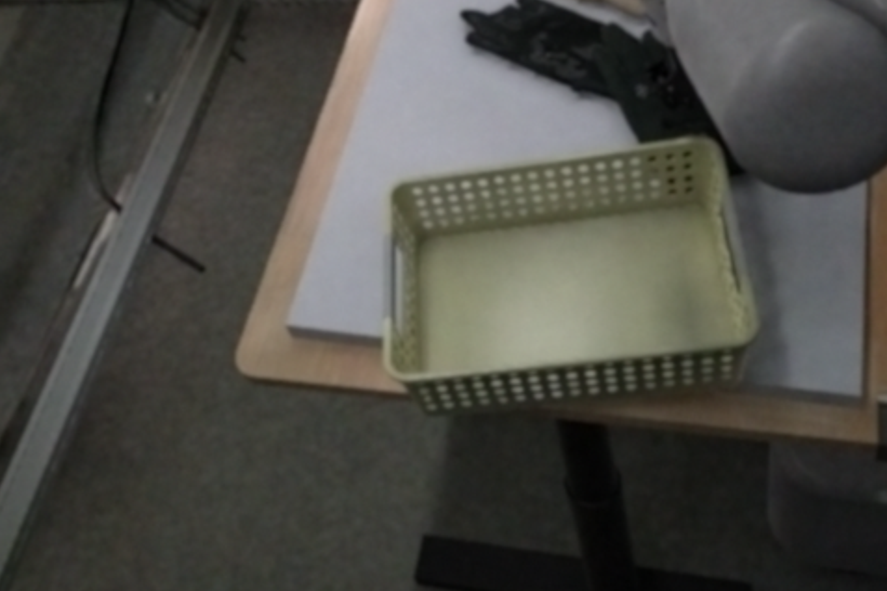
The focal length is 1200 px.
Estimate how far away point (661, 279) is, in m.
1.032
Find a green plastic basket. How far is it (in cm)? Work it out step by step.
Location: (644, 335)
Endpoints: (383, 295), (747, 259)
Span in the image = sqrt((747 - 383)^2 + (295 - 259)^2) = 366 px
Real span: about 29.2 cm
Distance from the camera = focal length * real span / span in the image = 1200 * 29.2 / 366 = 95.7 cm
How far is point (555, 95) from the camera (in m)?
1.200
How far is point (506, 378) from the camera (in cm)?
94.0
